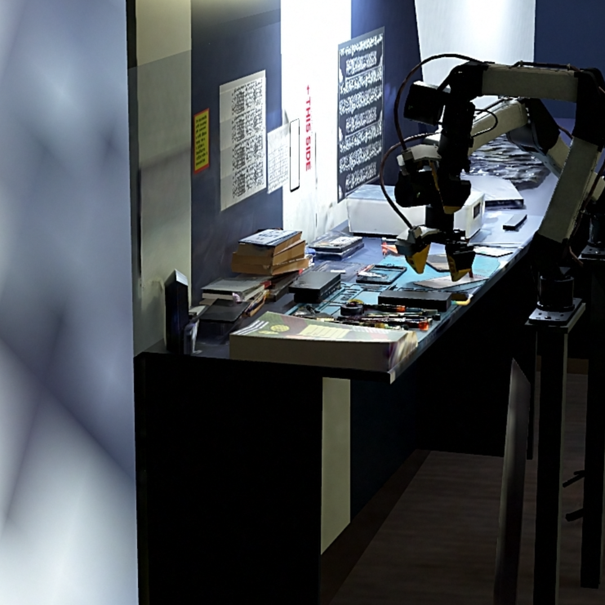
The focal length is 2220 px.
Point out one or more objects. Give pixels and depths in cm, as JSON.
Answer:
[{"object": "thick book", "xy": [352, 351], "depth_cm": 378.4}]

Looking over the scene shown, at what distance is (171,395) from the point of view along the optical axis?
153.79 inches

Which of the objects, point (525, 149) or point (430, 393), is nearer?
point (525, 149)

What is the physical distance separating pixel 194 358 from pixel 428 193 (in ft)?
2.287

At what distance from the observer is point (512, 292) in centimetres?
573.4

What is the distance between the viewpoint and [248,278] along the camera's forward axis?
4255mm

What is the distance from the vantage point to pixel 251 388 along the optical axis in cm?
385.8

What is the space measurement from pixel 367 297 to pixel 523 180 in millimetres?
1298

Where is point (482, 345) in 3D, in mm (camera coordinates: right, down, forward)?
(467, 113, 5788)

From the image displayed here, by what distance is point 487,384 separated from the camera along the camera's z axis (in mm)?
5807

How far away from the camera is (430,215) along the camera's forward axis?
4.377 metres

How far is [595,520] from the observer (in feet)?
15.887

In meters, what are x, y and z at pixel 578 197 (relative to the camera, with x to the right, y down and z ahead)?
(0.504, -0.192, 4.065)

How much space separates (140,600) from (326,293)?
28.03 inches

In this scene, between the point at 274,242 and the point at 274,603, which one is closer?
the point at 274,603

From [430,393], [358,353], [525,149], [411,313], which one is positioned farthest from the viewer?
[430,393]

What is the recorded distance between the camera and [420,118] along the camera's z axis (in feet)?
13.533

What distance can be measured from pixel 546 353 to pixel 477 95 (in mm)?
500
